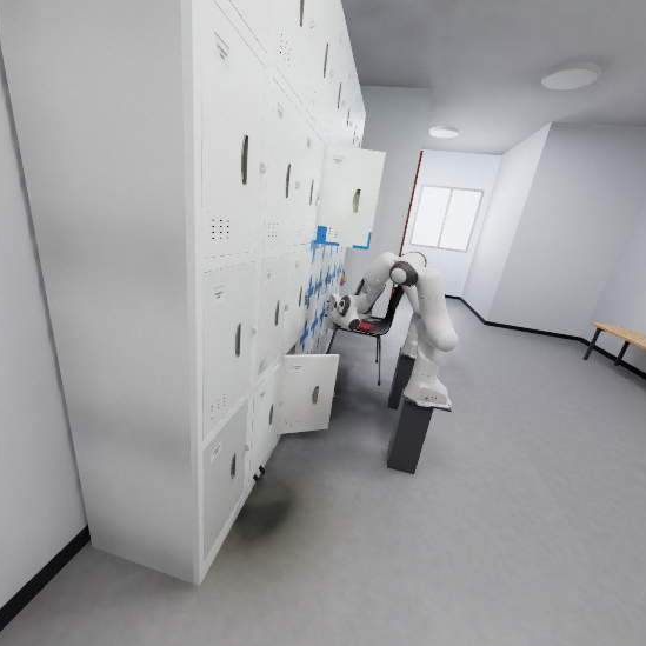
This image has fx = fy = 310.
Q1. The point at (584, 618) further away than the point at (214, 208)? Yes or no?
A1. yes

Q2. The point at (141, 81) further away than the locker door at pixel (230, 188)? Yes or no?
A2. no

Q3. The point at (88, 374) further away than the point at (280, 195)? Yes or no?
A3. no

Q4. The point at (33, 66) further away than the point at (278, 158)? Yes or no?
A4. no

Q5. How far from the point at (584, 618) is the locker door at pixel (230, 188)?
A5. around 177.0 centimeters

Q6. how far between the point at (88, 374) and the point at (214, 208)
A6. around 56.4 centimeters

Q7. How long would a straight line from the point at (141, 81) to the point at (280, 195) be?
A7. around 53.5 centimeters

